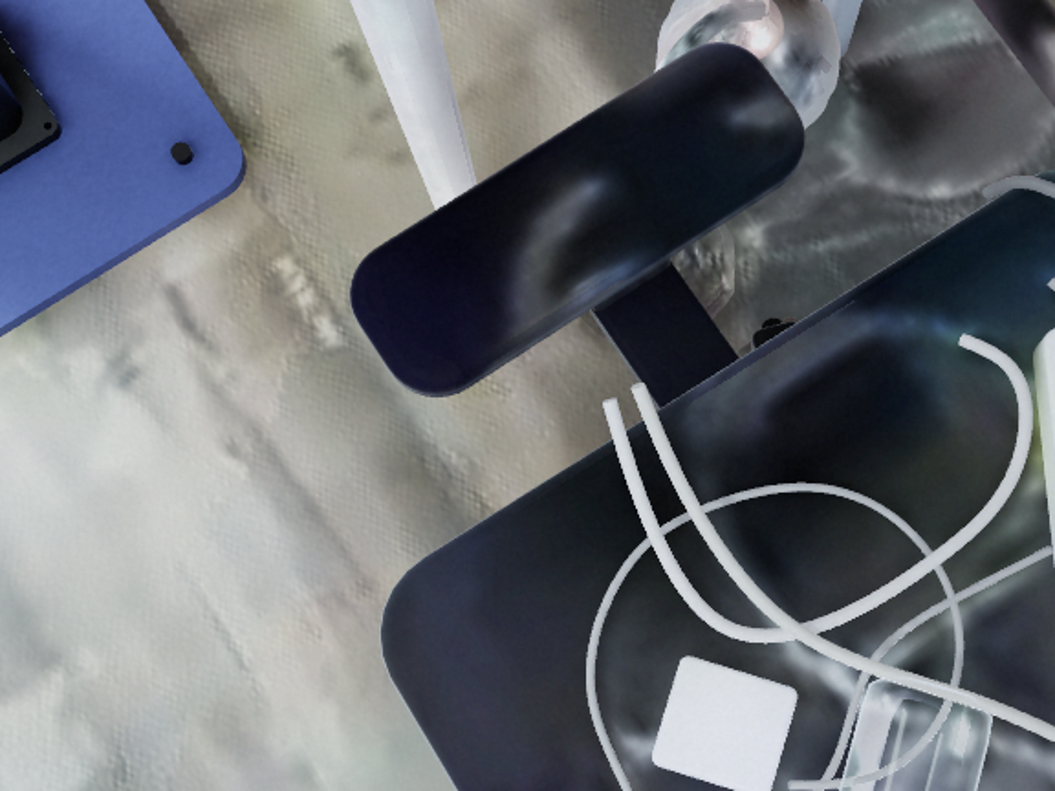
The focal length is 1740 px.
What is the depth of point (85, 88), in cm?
139.7
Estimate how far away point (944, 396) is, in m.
0.92
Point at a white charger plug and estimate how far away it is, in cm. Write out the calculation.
Pixel: (707, 733)
Endpoints: (665, 708), (783, 745)
Apparent span = √((783 − 665)² + (745 − 708)²) = 124 px
Physical span ≈ 6.1 cm
Depth = focal length × physical span ÷ apparent span = 1740 × 6.1 ÷ 124 = 85.6 cm
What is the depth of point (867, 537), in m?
0.91
